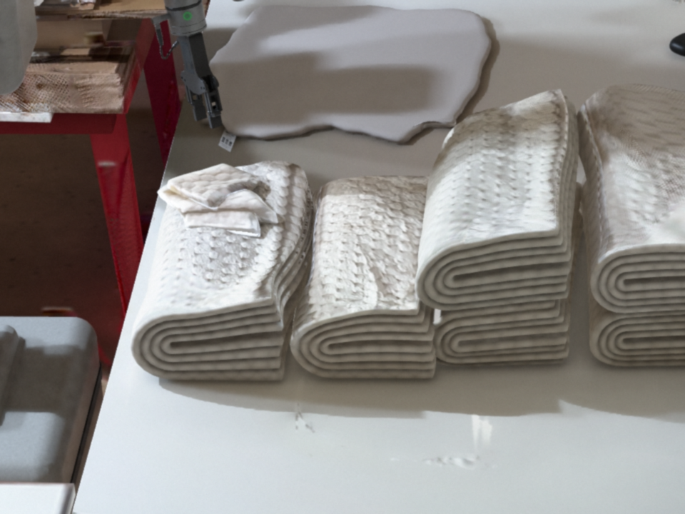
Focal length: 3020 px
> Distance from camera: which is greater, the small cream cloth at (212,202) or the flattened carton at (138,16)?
flattened carton
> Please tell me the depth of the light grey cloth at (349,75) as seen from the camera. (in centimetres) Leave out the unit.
517
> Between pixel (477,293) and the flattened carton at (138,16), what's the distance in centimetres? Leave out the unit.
132
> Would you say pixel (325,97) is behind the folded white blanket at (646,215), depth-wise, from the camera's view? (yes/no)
yes
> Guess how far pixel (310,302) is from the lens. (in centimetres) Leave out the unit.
442
